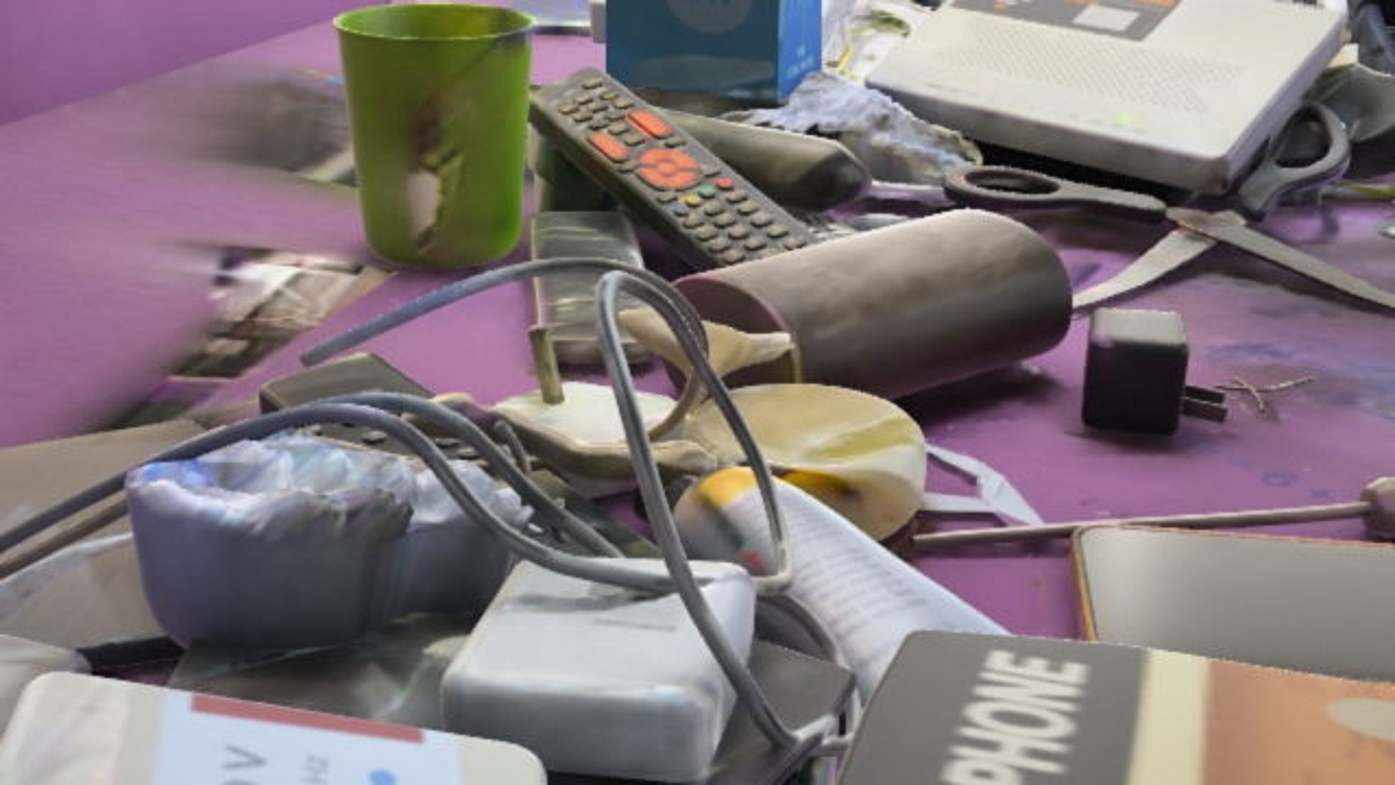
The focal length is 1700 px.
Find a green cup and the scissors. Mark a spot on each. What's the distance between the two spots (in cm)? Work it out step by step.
Green cup: pixel (467, 145), depth ≈ 63.1 cm
Scissors: pixel (1271, 192), depth ≈ 70.3 cm
Gap across the image ≈ 32.2 cm
Depth gap = 70.3 − 63.1 = 7.2 cm
Distance = √(gap across the image² + depth gap²) = √(32.2² + 7.2²) = 33.0 cm
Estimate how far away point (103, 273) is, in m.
0.641
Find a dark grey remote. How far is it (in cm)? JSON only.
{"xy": [622, 153], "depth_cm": 66.8}
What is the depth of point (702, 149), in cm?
67.7
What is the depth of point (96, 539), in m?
0.428
